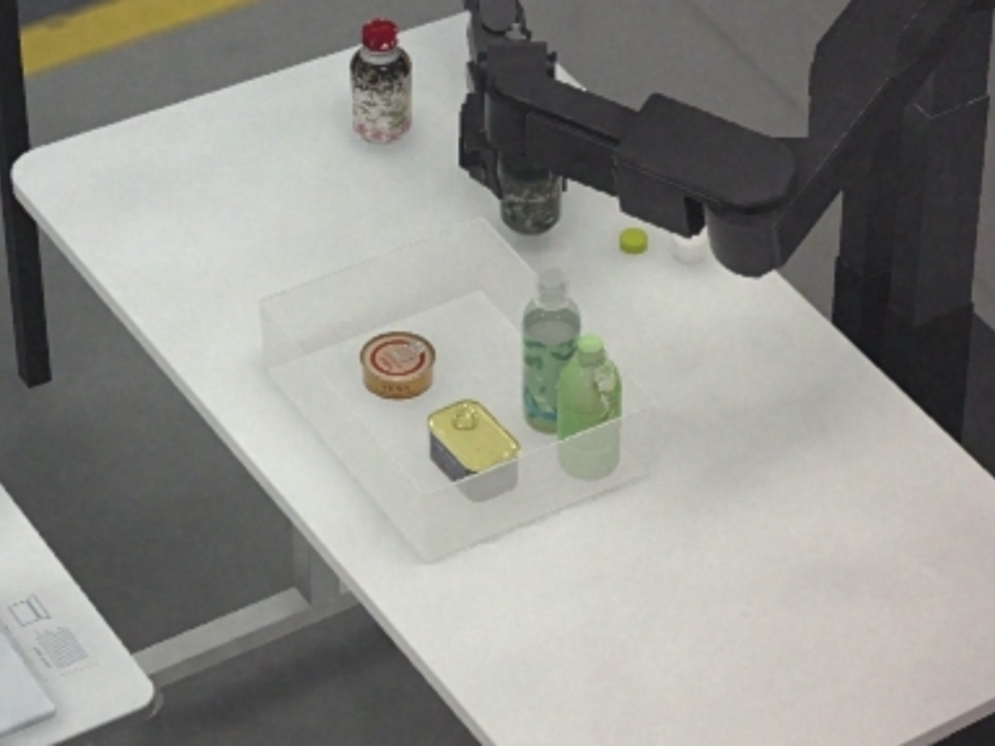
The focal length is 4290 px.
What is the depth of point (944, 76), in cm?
439.2
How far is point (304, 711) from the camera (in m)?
5.009
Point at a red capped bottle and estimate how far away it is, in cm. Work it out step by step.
Pixel: (382, 91)
Opposite edges: (350, 94), (411, 94)
Apparent span = 411 - 350 = 61 px
Real span ≈ 6.5 cm
Distance from the camera = focal length · real span / apparent span = 4290 · 6.5 / 61 = 457.1 cm
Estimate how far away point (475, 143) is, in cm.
415.2
